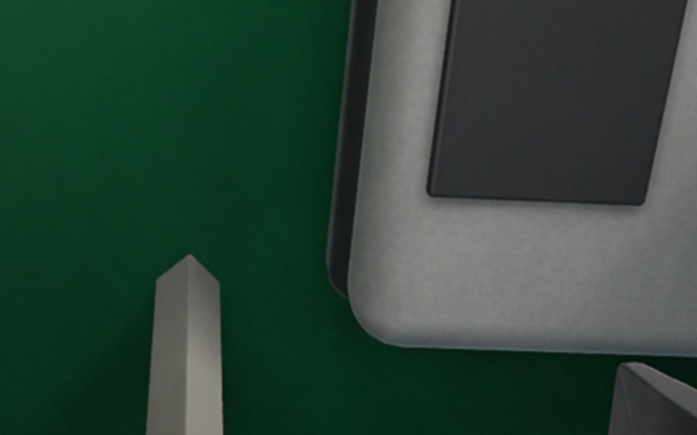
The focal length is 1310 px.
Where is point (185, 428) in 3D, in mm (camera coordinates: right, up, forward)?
(-111, -144, 895)

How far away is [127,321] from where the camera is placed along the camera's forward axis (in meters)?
1.139

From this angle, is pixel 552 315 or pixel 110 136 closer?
pixel 552 315

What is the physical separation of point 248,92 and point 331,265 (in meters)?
0.157

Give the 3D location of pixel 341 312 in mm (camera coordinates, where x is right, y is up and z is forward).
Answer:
(-7, -83, 1155)

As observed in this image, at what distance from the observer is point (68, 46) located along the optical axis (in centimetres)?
101.9

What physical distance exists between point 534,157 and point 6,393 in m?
0.551

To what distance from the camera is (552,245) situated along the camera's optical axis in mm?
913

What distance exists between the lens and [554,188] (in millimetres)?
885

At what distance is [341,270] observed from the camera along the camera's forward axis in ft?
3.320

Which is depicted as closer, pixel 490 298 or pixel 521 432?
pixel 490 298

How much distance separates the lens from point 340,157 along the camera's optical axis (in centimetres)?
98.6

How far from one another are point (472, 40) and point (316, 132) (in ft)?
0.880

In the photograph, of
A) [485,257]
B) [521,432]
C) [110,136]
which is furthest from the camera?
[521,432]

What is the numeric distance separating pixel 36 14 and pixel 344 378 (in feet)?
1.398

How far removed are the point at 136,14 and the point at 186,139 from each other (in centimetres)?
11.3

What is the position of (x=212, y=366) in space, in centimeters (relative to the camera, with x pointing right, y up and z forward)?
(-10.3, -11.3, 100.1)

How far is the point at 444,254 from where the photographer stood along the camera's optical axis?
0.908m

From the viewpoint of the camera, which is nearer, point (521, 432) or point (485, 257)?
point (485, 257)

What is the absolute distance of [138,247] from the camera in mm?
1107

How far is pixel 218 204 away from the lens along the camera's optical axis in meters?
1.096

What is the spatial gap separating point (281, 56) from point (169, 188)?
148 mm

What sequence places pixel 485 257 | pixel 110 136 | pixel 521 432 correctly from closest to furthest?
pixel 485 257 → pixel 110 136 → pixel 521 432
